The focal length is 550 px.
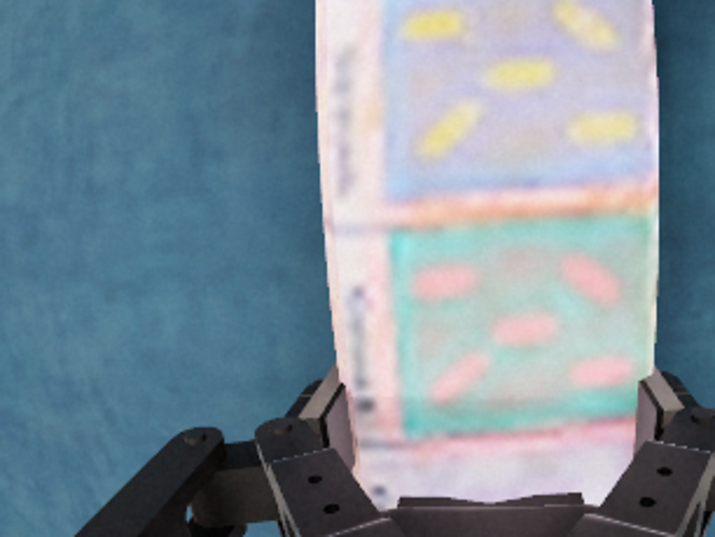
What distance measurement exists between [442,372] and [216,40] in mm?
130

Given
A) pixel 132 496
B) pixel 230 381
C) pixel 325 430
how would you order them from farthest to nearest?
pixel 230 381 → pixel 325 430 → pixel 132 496

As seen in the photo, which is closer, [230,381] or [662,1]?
[662,1]

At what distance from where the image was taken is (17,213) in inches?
8.17

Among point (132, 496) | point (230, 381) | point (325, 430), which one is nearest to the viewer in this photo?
point (132, 496)

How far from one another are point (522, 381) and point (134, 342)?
14.9 cm

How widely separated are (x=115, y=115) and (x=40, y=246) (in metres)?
0.07

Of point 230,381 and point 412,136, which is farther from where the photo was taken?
point 230,381

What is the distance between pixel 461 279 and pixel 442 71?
47 millimetres

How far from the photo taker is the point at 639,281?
4.47 inches

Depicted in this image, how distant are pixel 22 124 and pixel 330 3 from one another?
0.16m

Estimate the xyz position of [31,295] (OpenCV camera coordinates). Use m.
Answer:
(-0.143, 0.010, 0.214)

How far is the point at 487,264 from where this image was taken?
0.12 metres

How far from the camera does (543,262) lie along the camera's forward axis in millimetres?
118

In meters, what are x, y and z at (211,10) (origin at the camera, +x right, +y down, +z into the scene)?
(-0.053, -0.086, 0.171)

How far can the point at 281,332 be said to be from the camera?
187 mm

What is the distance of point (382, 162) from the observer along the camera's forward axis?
123 millimetres

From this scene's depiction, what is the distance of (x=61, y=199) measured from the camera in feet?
0.66

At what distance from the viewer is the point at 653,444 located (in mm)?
79

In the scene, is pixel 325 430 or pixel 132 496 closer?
pixel 132 496

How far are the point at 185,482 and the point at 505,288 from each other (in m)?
0.08

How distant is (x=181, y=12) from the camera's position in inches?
6.85

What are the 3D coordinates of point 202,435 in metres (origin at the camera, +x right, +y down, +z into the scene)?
(-0.034, 0.034, 0.111)
